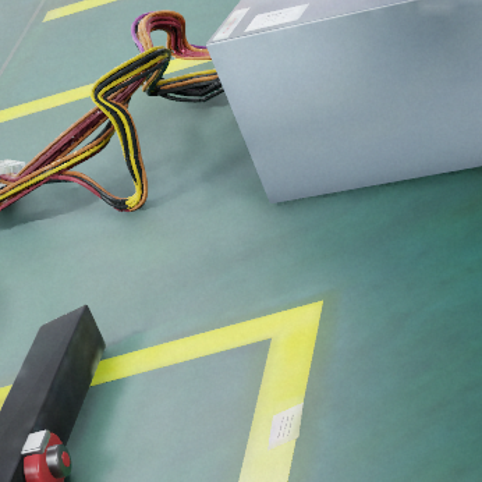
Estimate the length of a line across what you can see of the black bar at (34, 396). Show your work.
Real size ≈ 3.0 cm
Opposite edges: (11, 385), (77, 417)
Apparent size = √((77 − 11)² + (417 − 385)²) = 73 px
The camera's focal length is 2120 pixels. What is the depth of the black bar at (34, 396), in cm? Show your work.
Depth = focal length × real size ÷ apparent size = 2120 × 3.0 ÷ 73 = 87.1 cm
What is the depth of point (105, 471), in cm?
83.5
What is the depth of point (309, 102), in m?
0.976
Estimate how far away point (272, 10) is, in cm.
98.9
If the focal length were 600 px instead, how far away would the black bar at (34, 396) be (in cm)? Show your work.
Depth = focal length × real size ÷ apparent size = 600 × 3.0 ÷ 73 = 24.7 cm
